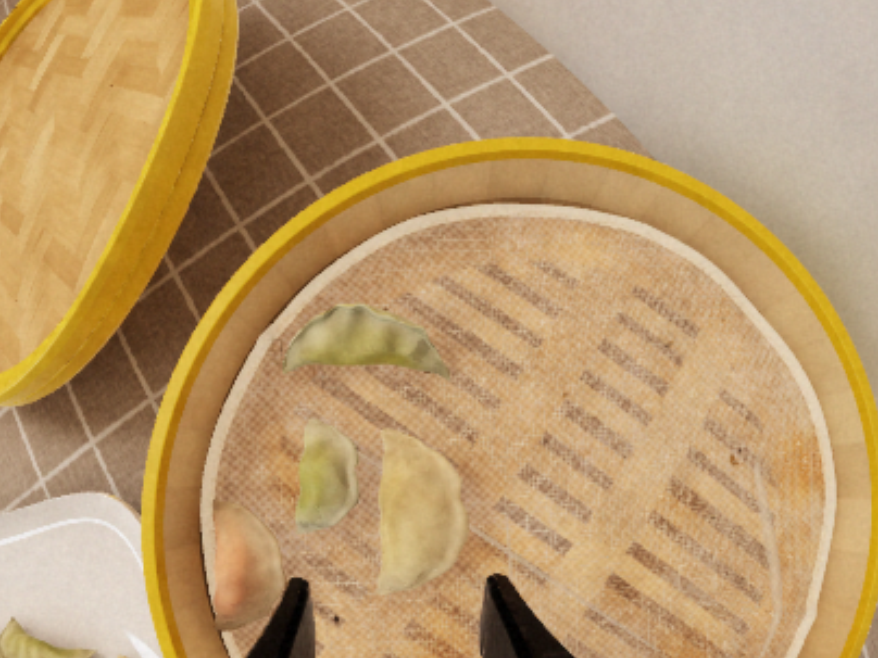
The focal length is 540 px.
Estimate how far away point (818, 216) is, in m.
0.15
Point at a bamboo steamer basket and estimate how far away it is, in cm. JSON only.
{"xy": [674, 216], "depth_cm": 17.4}
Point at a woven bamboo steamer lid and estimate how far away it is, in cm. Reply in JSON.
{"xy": [120, 72], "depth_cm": 18.7}
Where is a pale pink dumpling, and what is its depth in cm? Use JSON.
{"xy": [246, 543], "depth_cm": 17.8}
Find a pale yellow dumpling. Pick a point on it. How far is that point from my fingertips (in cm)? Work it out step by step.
Where the fingertips would meet: at (398, 605), depth ≈ 12.7 cm
Pale yellow dumpling: at (407, 537), depth ≈ 16.6 cm
Forward = object depth - fingertip depth = 16.6 - 12.7 = 3.9 cm
Right of the fingertips ≈ 0.4 cm
Down from the fingertips ≈ -0.8 cm
Distance = sqrt(forward^2 + right^2 + down^2) = sqrt(3.9^2 + 0.4^2 + (-0.8)^2) = 4.0 cm
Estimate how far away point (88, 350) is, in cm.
18.8
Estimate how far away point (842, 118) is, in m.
0.12
